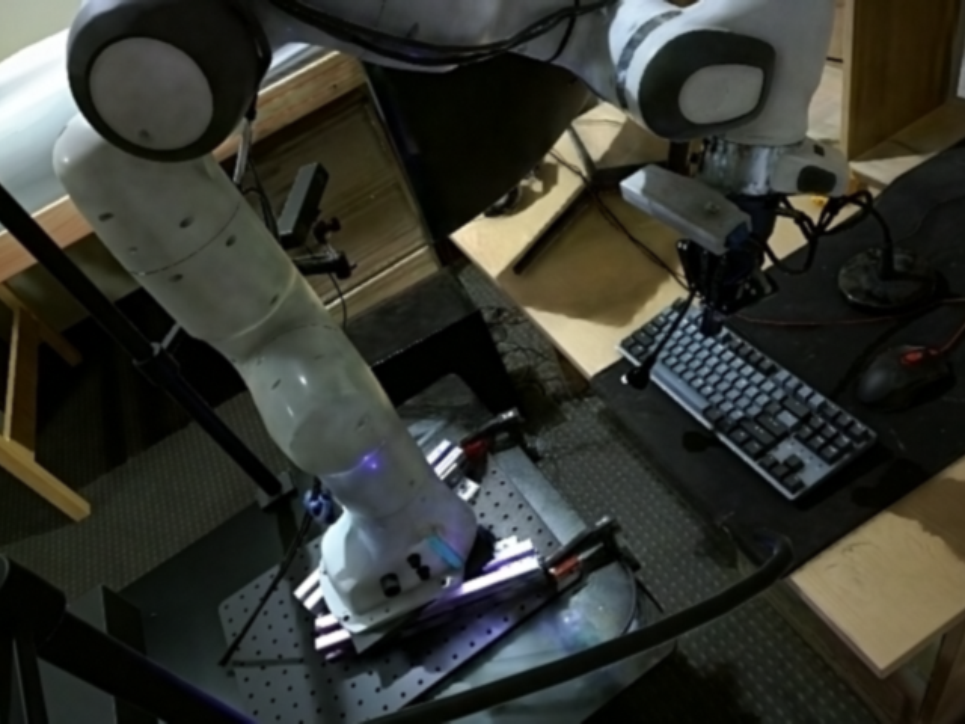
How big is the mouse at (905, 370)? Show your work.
Physical size ~ 11.7 cm
Edge pixels: (861, 404), (933, 349)
Apparent size = sqrt((933 - 861)**2 + (404 - 349)**2) = 91 px
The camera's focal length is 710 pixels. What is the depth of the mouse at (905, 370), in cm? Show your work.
Distance = focal length * physical size / apparent size = 710 * 11.7 / 91 = 91.3 cm
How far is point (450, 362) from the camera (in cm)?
184.2
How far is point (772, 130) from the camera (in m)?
0.603
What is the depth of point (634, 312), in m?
1.149
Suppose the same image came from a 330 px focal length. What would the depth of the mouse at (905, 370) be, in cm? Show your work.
Distance = focal length * physical size / apparent size = 330 * 11.7 / 91 = 42.4 cm
